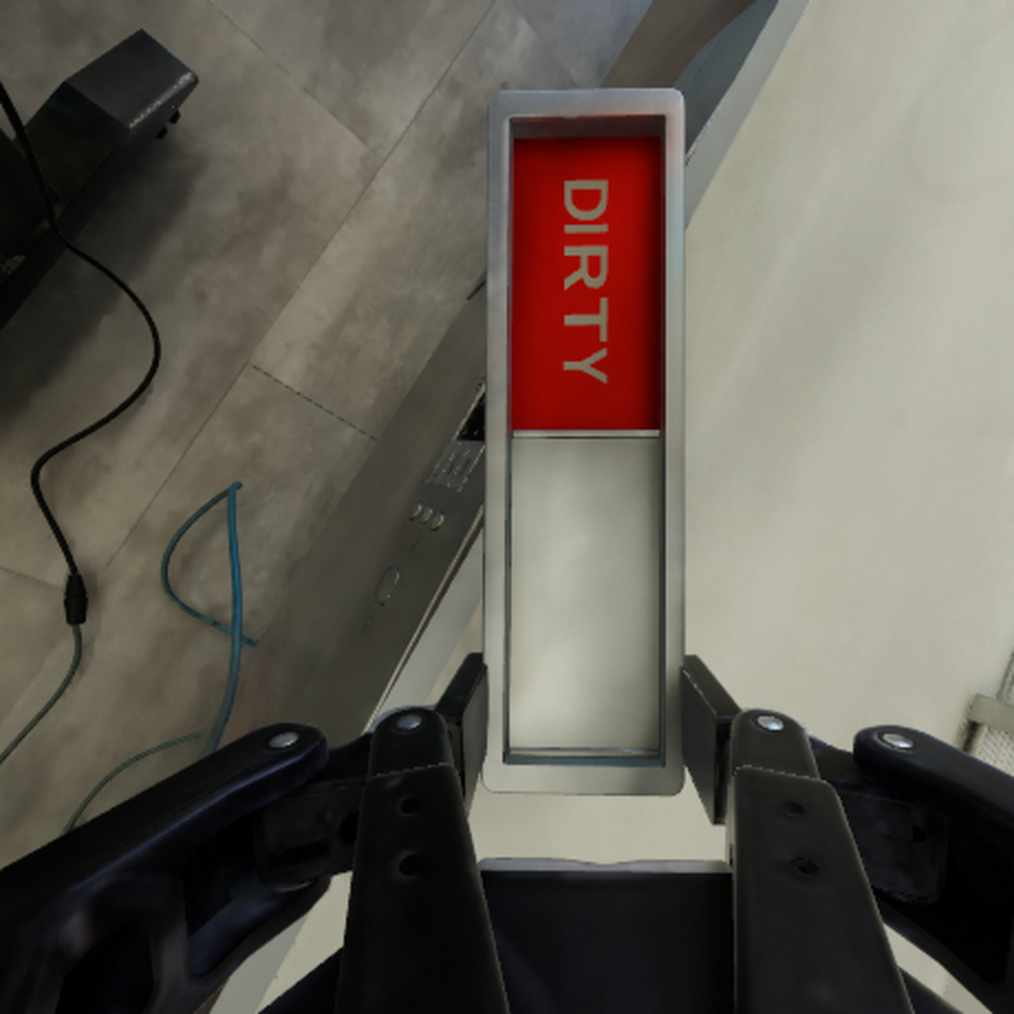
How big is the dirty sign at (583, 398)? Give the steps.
Real size: about 17.6 cm
Endpoints: (583, 90), (583, 795)
Apparent size = 795 - 90 = 705 px
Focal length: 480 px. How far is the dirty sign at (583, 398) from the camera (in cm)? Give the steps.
Depth = focal length * real size / apparent size = 480 * 17.6 / 705 = 12.0 cm
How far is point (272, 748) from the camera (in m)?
0.075
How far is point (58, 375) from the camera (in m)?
0.726
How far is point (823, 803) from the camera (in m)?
0.055
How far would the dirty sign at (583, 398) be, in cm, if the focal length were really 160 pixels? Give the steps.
Depth = focal length * real size / apparent size = 160 * 17.6 / 705 = 4.0 cm
